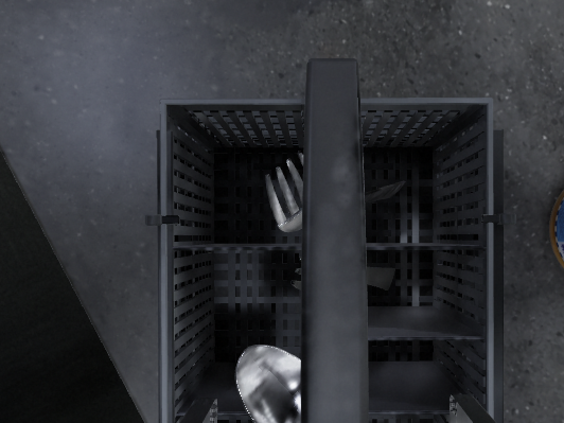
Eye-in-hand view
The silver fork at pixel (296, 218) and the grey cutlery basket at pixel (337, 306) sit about 2.9 inches from each other.
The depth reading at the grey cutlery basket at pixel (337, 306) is 7.6 inches.
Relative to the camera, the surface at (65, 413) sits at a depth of 54.5 inches.
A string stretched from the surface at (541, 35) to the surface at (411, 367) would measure 8.6 inches.
